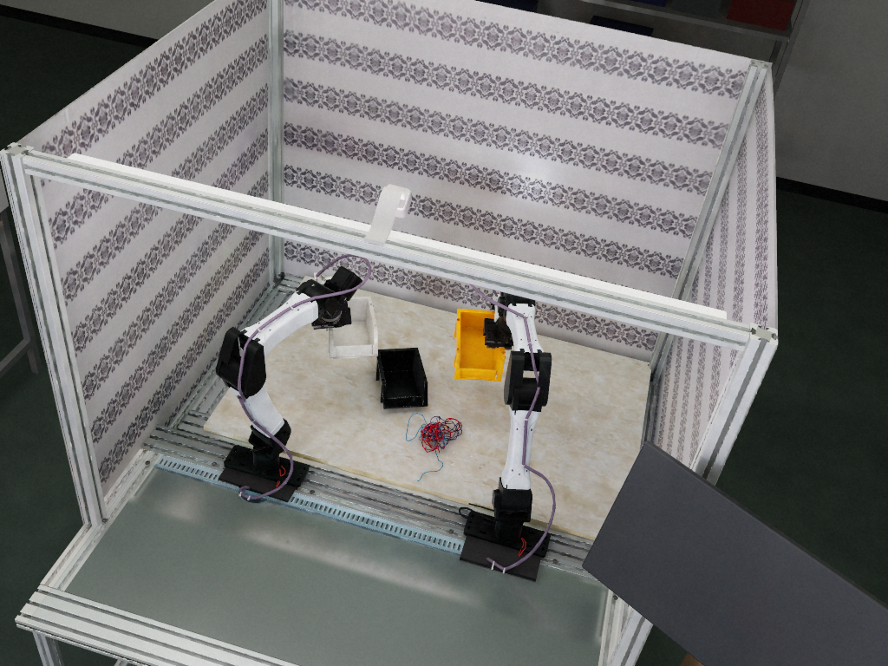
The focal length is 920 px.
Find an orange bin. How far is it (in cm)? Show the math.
Pixel: (466, 362)
Opposite edges: (479, 310), (479, 379)
Span in the image = 379 - 310 = 69 px
Physical span ≈ 18.2 cm
Distance = focal length · physical span / span in the image = 920 · 18.2 / 69 = 242.7 cm
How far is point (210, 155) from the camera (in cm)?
223.6
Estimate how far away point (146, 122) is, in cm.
189.6
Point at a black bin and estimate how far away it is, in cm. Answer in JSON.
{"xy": [396, 369], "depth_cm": 257.5}
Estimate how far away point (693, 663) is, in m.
2.081
